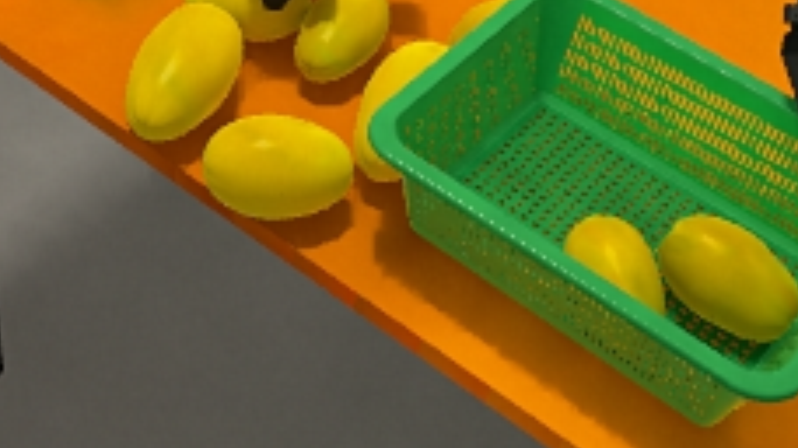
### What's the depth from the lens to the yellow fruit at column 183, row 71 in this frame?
44.9 inches.

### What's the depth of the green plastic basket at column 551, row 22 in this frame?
47.1 inches.

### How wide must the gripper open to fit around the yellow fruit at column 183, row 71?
I'd estimate 3.0 inches.

